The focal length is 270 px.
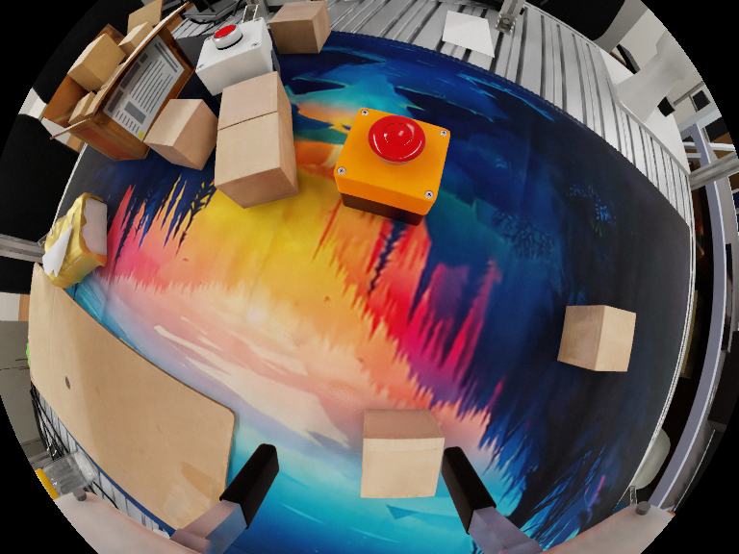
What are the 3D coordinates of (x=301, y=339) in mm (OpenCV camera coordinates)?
(-60, 56, 227)

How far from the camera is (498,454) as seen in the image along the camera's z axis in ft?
0.70

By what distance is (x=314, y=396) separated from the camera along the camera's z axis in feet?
0.73

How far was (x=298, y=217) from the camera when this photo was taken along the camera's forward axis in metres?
0.24

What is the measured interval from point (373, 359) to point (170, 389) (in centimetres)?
22.5

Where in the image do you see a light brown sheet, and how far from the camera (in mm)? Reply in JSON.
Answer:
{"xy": [143, 448], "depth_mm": 206}

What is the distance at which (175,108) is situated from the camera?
0.626 feet

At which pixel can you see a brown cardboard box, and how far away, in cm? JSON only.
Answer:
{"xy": [140, 103], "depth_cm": 19.8}

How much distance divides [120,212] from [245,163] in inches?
9.64

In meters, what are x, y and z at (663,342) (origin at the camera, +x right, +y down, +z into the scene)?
(0.453, 0.102, 0.220)

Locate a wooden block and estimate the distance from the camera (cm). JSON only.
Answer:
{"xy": [401, 452], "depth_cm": 16.1}

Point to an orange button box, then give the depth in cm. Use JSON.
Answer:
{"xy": [399, 150], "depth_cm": 15.9}

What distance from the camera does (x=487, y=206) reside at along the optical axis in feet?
0.78

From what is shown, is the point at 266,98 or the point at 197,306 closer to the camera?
the point at 266,98

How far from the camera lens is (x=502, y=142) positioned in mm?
245

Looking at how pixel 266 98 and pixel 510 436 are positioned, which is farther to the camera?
pixel 510 436

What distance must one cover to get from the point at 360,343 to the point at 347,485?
15.3 centimetres

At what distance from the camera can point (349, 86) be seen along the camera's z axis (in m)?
0.25

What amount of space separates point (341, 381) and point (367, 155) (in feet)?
0.61

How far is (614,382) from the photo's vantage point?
0.22 m
